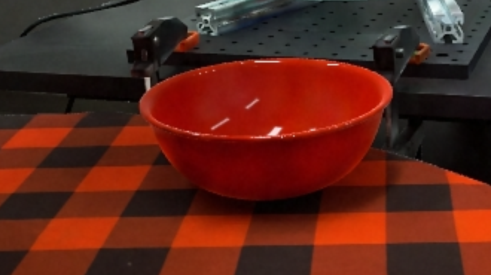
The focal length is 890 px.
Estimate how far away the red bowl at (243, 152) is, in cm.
54.0
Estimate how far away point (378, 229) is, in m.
0.514
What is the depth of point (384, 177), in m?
0.583
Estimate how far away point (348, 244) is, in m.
0.498
